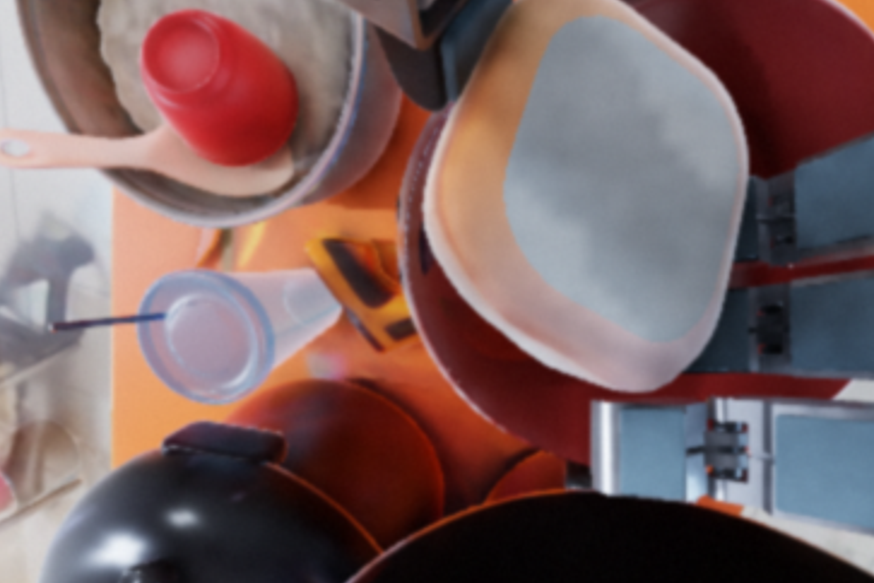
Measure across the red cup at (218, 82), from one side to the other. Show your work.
True span: about 7.9 cm
Opposite edges: (172, 129), (260, 41)
Span in pixels = sqrt((260 - 172)^2 + (129 - 41)^2) = 124 px
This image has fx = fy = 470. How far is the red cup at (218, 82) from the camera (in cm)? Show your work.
Depth = focal length * true span / span in pixels = 470 * 7.9 / 124 = 29.9 cm
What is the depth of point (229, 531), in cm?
27.2
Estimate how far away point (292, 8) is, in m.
0.313
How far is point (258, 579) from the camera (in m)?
0.268
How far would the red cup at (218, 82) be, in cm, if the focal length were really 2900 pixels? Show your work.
Depth = focal length * true span / span in pixels = 2900 * 7.9 / 124 = 184.8 cm
